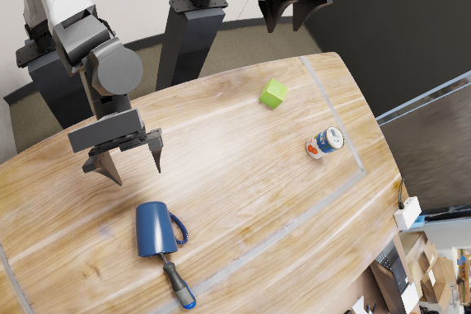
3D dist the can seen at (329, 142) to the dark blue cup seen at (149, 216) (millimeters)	473
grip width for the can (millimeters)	63
